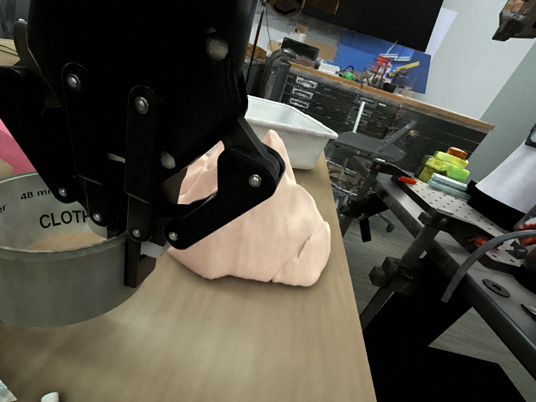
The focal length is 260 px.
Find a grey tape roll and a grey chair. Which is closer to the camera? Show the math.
Grey tape roll: pixel (89, 277), depth: about 12.2 cm
Grey chair: pixel (342, 140), depth: about 187.0 cm
Compare the depths: 12.2 < 187.0
Closer: grey tape roll
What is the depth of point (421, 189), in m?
0.504
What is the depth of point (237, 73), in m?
0.090
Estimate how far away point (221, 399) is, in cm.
17.8
